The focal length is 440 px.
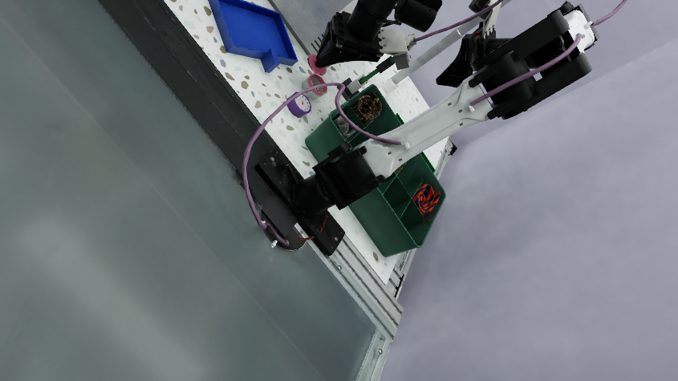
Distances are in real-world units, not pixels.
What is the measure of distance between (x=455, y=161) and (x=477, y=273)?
58.5 cm

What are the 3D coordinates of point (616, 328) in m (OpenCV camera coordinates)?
(0.337, 0.167, 0.522)

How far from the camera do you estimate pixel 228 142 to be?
686 millimetres

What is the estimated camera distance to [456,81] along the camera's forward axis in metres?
0.87

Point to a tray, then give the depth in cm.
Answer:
[256, 42], 84.3 cm

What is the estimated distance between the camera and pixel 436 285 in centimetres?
84.9

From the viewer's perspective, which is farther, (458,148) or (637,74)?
(458,148)

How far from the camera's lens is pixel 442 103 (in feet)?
2.02

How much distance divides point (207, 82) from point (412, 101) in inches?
28.73

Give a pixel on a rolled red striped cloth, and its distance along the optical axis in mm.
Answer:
(425, 196), 989 mm

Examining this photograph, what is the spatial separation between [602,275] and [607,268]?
1.5 cm

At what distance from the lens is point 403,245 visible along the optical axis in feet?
2.74

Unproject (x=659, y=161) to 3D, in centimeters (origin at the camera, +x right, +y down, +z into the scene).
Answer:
(54.1, -4.9, 72.4)

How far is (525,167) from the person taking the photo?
100.6 cm

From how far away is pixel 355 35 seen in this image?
2.520 feet

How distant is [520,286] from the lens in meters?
0.69

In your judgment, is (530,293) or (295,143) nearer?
(530,293)

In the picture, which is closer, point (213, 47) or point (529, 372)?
point (529, 372)

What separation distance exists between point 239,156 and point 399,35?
37.8cm
